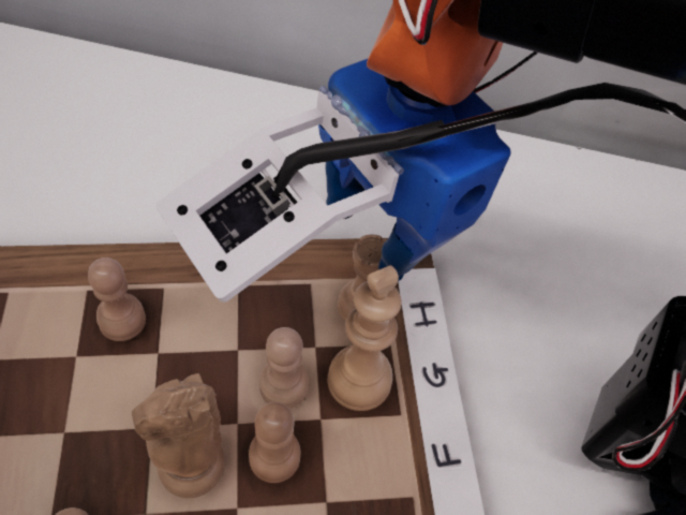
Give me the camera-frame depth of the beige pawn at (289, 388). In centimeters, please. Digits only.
32.3

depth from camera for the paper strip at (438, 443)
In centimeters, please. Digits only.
32.8

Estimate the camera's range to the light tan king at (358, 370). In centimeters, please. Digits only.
32.1

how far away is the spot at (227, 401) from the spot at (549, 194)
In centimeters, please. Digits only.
25.1

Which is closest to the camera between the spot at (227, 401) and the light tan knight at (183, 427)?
light tan knight at (183, 427)

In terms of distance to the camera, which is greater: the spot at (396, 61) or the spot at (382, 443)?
spot at (382, 443)

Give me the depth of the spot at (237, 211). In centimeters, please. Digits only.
24.2

